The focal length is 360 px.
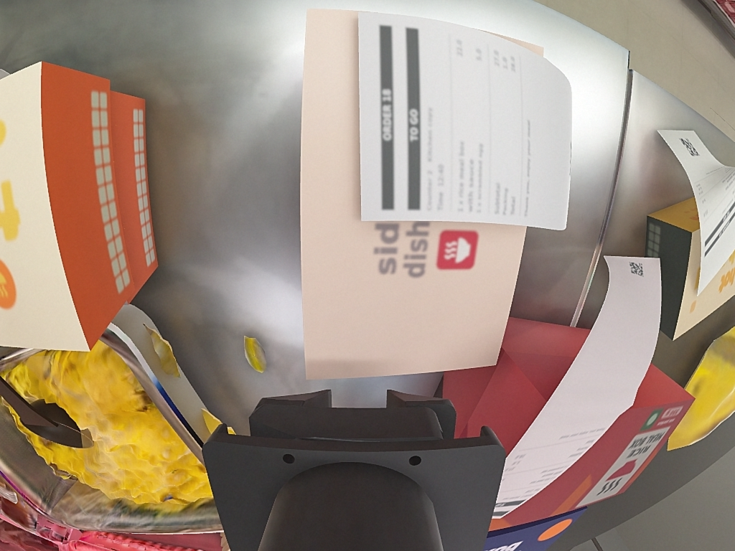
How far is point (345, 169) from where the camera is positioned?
5.51 inches

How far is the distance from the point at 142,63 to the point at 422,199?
183 mm

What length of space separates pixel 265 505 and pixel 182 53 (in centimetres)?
22.8

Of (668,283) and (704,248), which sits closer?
(704,248)

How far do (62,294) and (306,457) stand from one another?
107mm

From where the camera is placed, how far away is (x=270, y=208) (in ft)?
0.671

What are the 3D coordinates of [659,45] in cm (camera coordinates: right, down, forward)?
(120.6, -95.1, 89.6)

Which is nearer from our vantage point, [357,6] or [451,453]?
[451,453]

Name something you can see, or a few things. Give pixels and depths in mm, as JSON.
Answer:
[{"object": "red meal box", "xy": [609, 432], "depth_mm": 162}]

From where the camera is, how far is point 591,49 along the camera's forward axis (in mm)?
189

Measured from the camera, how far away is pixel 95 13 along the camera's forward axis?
133 millimetres

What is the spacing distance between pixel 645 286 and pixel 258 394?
303mm

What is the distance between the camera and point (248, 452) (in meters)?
0.101

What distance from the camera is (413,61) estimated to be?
0.120 m

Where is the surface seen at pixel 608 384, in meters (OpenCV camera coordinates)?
(0.127, 0.058, 0.153)

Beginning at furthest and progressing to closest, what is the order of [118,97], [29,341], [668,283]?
[668,283] > [118,97] > [29,341]

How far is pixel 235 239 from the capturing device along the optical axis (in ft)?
0.682

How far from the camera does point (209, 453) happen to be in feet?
0.332
